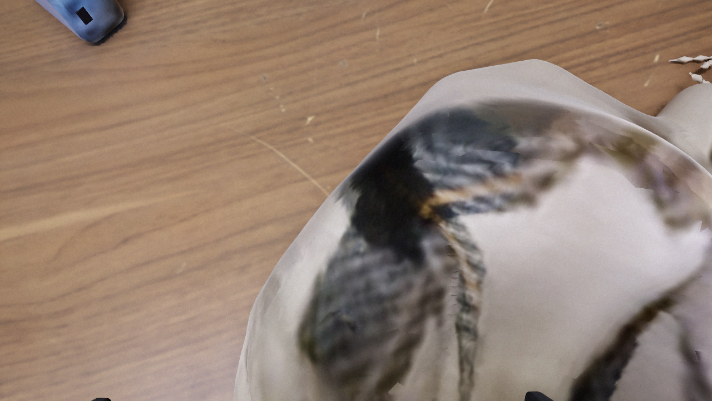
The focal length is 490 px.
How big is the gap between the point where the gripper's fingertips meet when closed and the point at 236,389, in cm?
7.1

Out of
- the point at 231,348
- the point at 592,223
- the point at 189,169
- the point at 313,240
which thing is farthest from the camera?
the point at 189,169

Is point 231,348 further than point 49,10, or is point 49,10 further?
point 49,10

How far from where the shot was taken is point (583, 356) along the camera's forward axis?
142mm

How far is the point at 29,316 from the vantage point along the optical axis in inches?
9.14

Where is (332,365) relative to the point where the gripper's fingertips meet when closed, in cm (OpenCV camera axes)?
(0.1, 0.4, 4.5)

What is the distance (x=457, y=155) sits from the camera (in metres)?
0.147

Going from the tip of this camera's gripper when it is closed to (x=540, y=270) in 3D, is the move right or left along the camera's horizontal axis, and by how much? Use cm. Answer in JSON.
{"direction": "right", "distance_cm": 6.3}

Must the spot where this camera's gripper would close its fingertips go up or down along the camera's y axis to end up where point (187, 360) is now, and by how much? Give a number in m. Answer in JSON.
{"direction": "down", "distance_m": 0.026}

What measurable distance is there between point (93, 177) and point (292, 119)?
0.357 feet

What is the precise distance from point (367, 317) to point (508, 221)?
2.08 inches

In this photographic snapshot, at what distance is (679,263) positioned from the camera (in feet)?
0.416

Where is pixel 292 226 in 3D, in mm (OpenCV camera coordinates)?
(-32, 13, 244)

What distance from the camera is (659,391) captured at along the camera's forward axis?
13.0cm

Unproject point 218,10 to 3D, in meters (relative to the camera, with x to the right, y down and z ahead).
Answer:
(-0.082, -0.113, 0.289)

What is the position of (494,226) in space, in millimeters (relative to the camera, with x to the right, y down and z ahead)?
(42, 8, 146)

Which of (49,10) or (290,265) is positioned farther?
(49,10)

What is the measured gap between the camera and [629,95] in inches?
10.39

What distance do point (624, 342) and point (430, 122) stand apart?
0.286 ft

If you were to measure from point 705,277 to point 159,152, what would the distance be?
0.790 ft

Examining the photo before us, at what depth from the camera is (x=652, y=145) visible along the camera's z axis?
13.4 centimetres

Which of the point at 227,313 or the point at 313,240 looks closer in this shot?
the point at 313,240

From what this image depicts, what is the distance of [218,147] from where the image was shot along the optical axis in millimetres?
259

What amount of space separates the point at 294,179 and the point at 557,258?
0.146m

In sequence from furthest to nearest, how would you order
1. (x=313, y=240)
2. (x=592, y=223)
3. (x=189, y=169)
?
1. (x=189, y=169)
2. (x=313, y=240)
3. (x=592, y=223)

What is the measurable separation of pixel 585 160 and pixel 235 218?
169mm

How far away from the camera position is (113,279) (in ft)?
0.778
